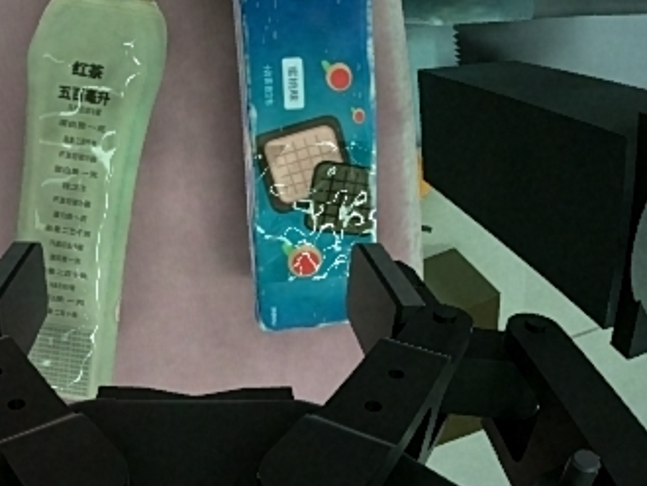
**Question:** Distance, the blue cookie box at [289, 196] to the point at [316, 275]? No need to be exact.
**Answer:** 4 cm

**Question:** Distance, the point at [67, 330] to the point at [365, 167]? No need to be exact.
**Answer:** 15 cm

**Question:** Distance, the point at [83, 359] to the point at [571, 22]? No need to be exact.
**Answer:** 73 cm

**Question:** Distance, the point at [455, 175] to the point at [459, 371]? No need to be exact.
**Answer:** 54 cm

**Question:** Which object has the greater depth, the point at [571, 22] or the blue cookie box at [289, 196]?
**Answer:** the point at [571, 22]

